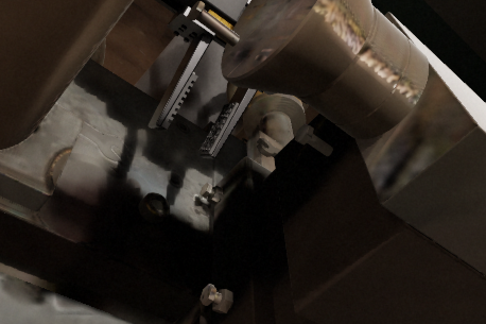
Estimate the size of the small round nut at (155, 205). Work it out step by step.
True size ≈ 1.9 cm
Opposite edges: (143, 218), (164, 197)
Apparent size = sqrt((164 - 143)^2 + (218 - 197)^2) = 30 px
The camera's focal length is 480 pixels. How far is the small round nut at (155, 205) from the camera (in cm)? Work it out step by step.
Distance from the camera = focal length * true size / apparent size = 480 * 1.9 / 30 = 30.4 cm
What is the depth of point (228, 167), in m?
0.42
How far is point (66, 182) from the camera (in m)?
0.28
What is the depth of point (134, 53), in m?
1.96
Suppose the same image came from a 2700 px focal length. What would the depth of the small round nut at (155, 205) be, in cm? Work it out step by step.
Distance from the camera = focal length * true size / apparent size = 2700 * 1.9 / 30 = 171.0 cm
